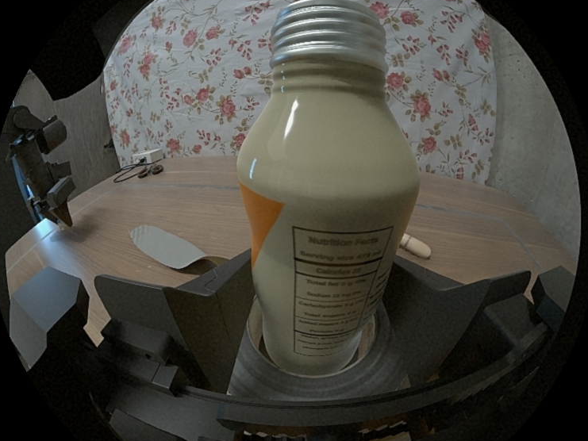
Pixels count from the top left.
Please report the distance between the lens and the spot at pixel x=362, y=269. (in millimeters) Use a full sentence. The camera sees the spot at pixel x=362, y=269 at a depth of 57 mm.
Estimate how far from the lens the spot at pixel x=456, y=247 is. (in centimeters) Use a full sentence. The distance from the camera to the spot at pixel x=456, y=247 is 24.0 cm.
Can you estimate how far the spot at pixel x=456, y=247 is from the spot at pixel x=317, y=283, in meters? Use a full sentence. In the real scene, the spot at pixel x=317, y=283 and the spot at pixel x=456, y=247 are separated by 0.292 m, point to point.
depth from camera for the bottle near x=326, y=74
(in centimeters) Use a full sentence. In camera coordinates, the bottle near x=326, y=74 has a depth of 4.2 cm.
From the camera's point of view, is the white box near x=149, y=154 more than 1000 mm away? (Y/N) N
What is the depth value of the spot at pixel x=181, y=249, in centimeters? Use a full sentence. The z-distance from the camera to the spot at pixel x=181, y=249 is 24.4 cm.
